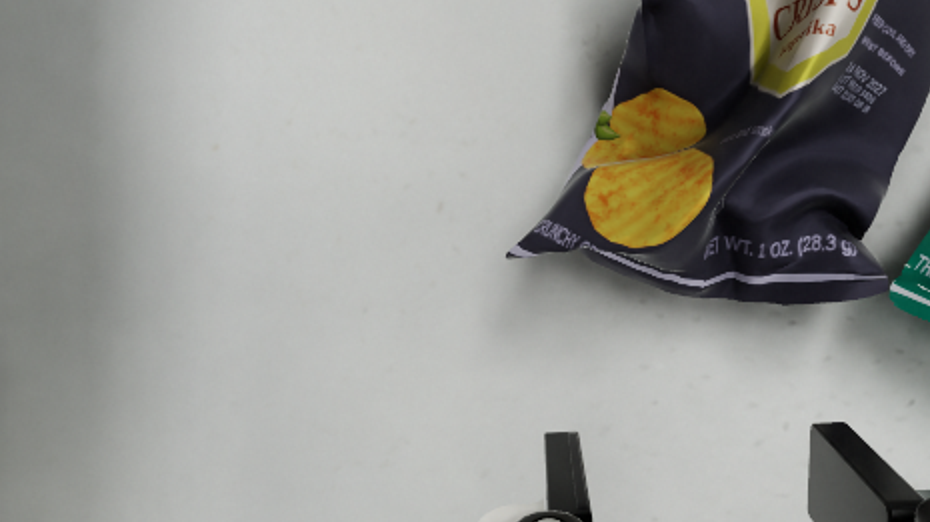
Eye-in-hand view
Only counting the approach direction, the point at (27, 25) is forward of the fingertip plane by 0.163 metres.
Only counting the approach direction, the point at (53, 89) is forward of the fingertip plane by 0.160 metres.
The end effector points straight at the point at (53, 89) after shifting 0.215 metres left and 0.083 metres up.
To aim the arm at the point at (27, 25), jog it 0.224 metres left and 0.107 metres up.
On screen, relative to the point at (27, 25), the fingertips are lower.
